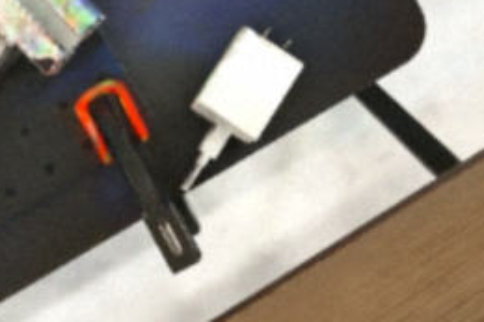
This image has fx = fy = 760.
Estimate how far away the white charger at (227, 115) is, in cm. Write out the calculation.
Physical size: about 8.8 cm
Edges: (182, 187), (273, 44)
Apparent size = sqrt((273 - 182)^2 + (187 - 44)^2) = 169 px
Distance from the camera = focal length * physical size / apparent size = 760 * 8.8 / 169 = 39.6 cm
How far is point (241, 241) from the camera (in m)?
1.163
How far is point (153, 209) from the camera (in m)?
0.384
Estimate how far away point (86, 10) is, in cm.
36.0
